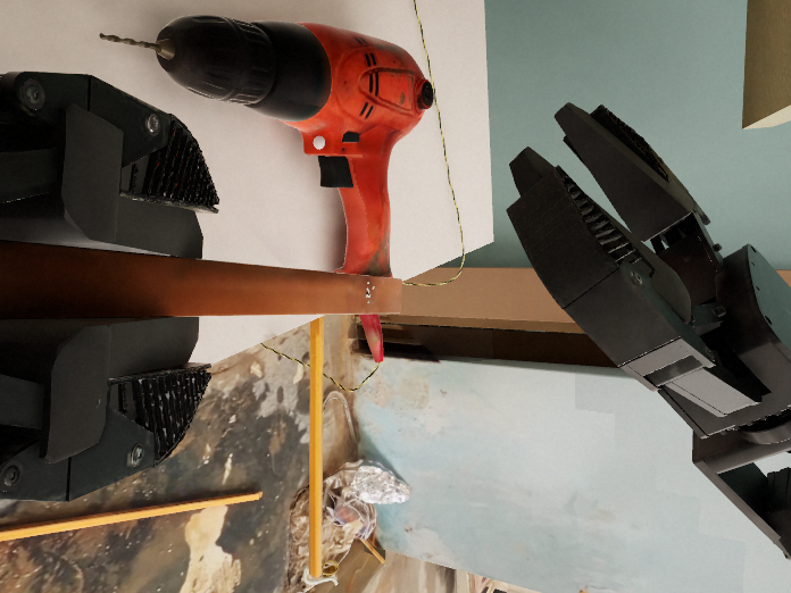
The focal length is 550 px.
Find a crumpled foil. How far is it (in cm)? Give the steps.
Position in the image: (364, 489)
Endpoints: (353, 475), (404, 500)
Size in pixels = sqrt((404 - 353)^2 + (500 - 475)^2) = 57 px
True size: about 14.8 cm
Depth = focal length * true size / size in pixels = 550 * 14.8 / 57 = 142.8 cm
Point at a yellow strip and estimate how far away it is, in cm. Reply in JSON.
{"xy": [314, 437], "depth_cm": 50.1}
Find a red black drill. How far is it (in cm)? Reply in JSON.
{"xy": [284, 66], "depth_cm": 30.7}
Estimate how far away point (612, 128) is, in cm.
28.7
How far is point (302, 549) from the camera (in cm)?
128.5
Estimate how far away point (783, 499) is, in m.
0.278
